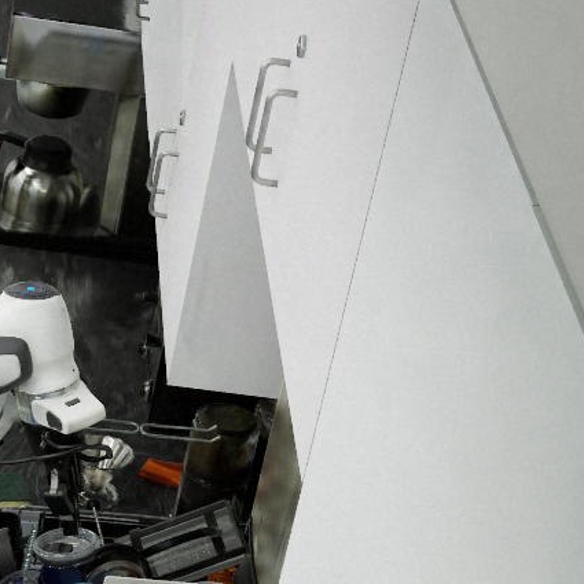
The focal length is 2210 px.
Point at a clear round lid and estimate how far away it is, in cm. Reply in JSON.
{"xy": [85, 546], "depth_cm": 295.4}
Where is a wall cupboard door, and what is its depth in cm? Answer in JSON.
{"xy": [338, 177], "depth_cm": 195.1}
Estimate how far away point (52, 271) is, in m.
4.21
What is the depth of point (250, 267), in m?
2.92
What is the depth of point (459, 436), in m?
1.42
